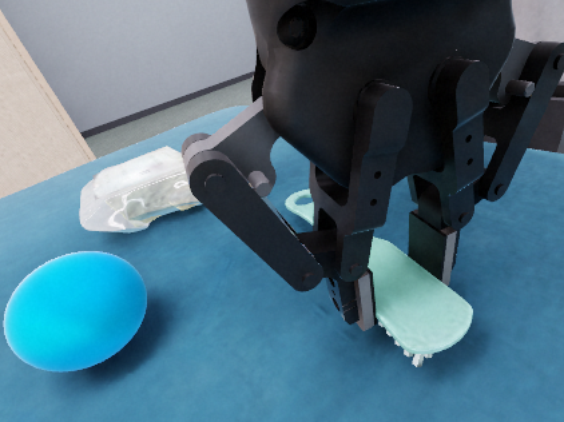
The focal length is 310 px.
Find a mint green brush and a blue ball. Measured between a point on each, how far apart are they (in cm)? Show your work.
Mint green brush: pixel (408, 298), depth ≈ 13.6 cm
Blue ball: pixel (96, 305), depth ≈ 15.2 cm
Difference across the image ≈ 15.0 cm
Depth difference = 15.2 - 13.6 = 1.6 cm
Total distance = √(difference across the image² + depth difference²) = √(15.0² + 1.6²) = 15.1 cm
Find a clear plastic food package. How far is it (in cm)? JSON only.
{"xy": [115, 204], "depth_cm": 26.8}
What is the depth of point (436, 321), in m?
0.12
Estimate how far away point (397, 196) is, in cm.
25.5
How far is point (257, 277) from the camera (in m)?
0.21
